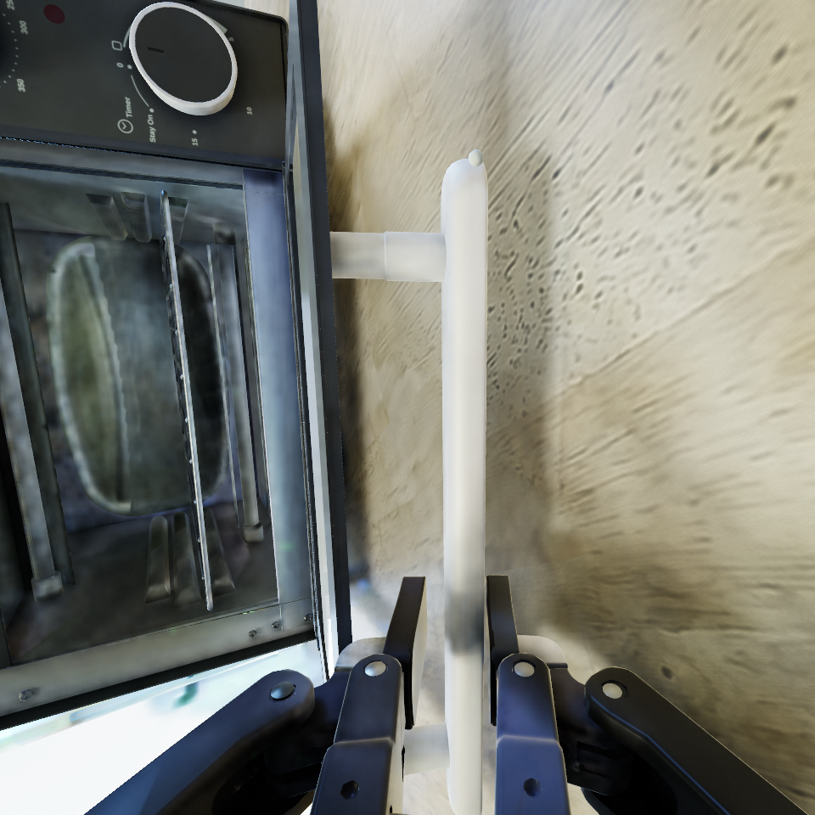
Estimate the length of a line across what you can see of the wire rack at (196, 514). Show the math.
Actual size ~ 24.4 cm
Opposite edges: (160, 191), (209, 610)
Size in the image = sqrt((209 - 160)**2 + (610 - 191)**2) = 422 px
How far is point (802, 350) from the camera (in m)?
0.08
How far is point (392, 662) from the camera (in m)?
0.11
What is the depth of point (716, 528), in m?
0.10
